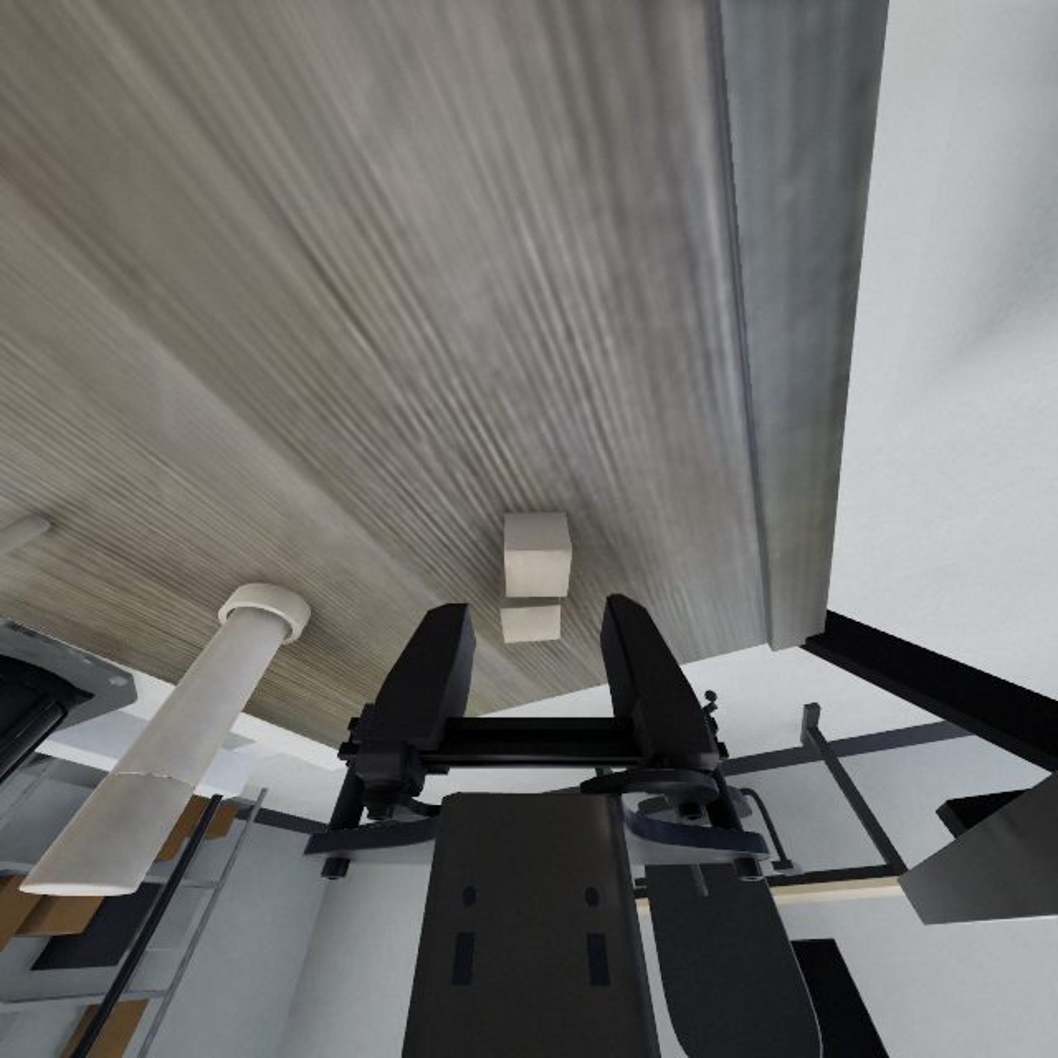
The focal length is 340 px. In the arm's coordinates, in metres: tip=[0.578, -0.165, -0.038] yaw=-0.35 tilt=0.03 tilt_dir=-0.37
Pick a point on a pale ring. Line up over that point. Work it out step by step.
Pale ring: at (298, 610)
Where the gripper would land: (534, 563)
Offset right in the image: about -0.133 m
Offset up in the image: about -0.055 m
Image right, in the arm's axes = (cos(yaw), sin(yaw)) = (cos(-0.35), sin(-0.35)) = (0.939, -0.343)
Image up, in the arm's axes = (-sin(yaw), cos(yaw)) = (0.343, 0.939)
Move = offset right * image right + offset up * image up = -0.133 * (0.939, -0.343) + (-0.055) * (0.343, 0.939) = (-0.144, -0.006) m
Goal = tip + move = (0.578, -0.165) + (-0.144, -0.006) = (0.434, -0.171) m
Distance to move = sqrt((-0.144)^2 + (-0.006)^2) = 0.144 m
Lined up already (within 0.02 m)? 0.144 >= 0.02, so no
